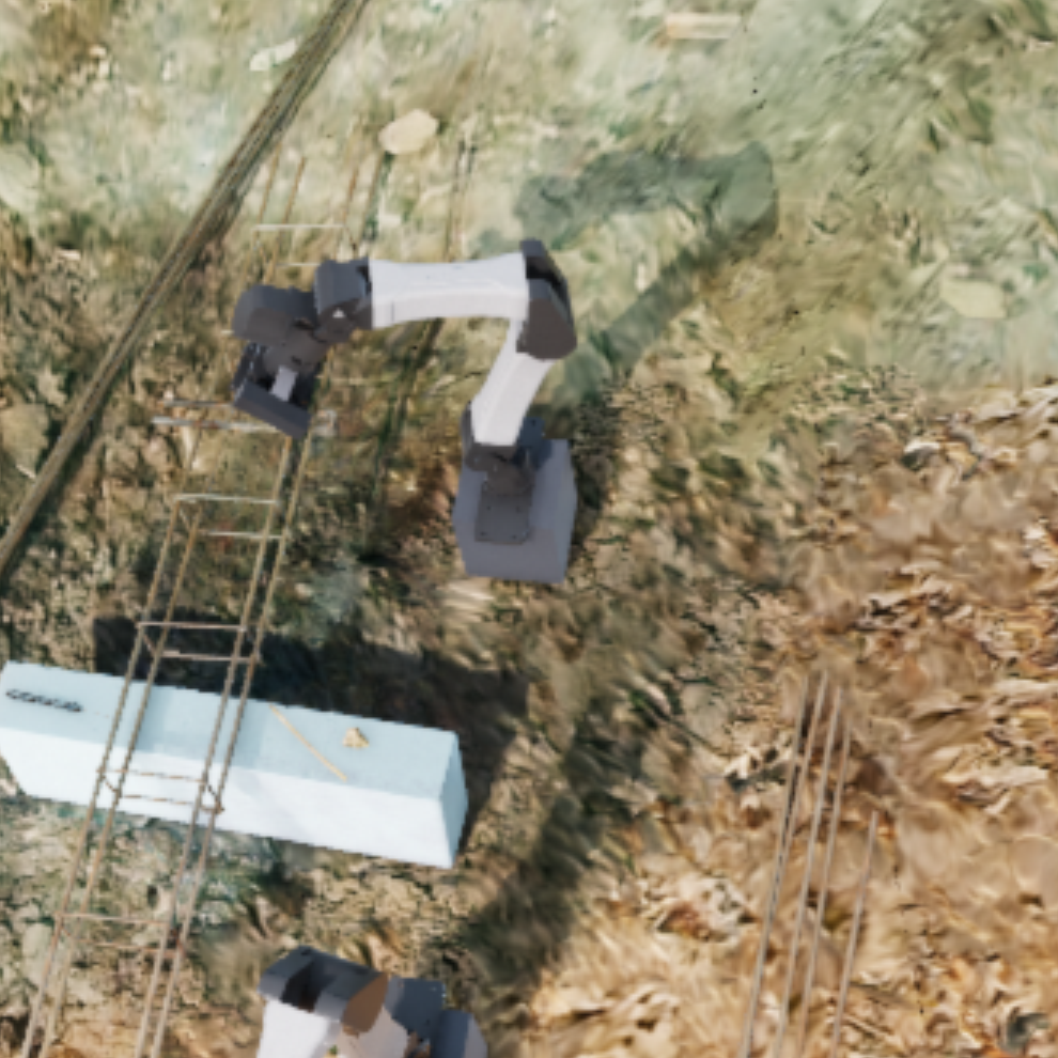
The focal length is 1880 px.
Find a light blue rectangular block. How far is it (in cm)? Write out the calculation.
Location: (418, 793)
Edge pixels: (231, 762), (467, 803)
Size in the image = √((467 - 231)² + (803 - 762)²) = 240 px
Physical size ≈ 31.7 cm
Distance from the camera = focal length · physical size / size in the image = 1880 · 31.7 / 240 = 248.3 cm
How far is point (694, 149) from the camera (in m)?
2.989
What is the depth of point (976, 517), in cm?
265.2
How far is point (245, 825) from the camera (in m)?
2.484
